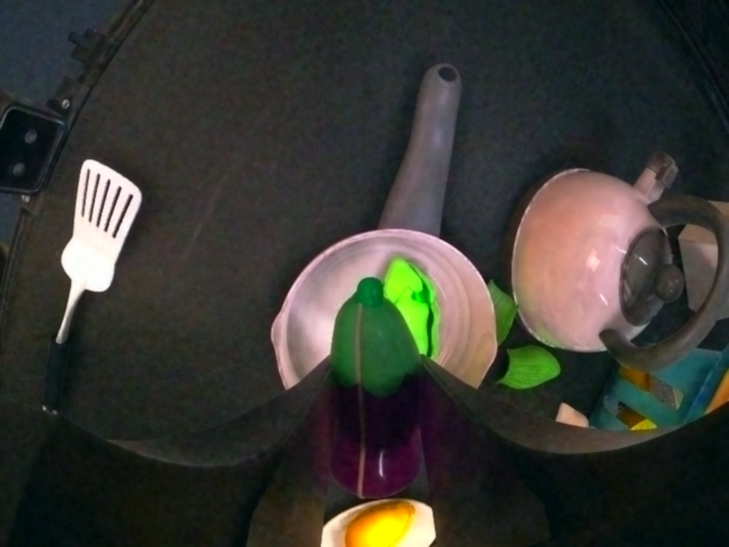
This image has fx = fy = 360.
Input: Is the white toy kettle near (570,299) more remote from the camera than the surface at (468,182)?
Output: No.
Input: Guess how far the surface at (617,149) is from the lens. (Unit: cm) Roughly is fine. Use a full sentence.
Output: Relative to the camera, the surface at (617,149) sits at a depth of 22 cm.
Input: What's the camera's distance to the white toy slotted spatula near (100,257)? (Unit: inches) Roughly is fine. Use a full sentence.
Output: Looking through the camera, the white toy slotted spatula near (100,257) is about 6 in away.
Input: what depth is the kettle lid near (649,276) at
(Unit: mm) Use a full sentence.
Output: The distance from the camera to the kettle lid near (649,276) is 151 mm.
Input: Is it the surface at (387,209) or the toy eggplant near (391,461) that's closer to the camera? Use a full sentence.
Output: Comparing the surface at (387,209) and the toy eggplant near (391,461), the smaller distance from the camera belongs to the toy eggplant near (391,461).
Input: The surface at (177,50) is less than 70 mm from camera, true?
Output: No.
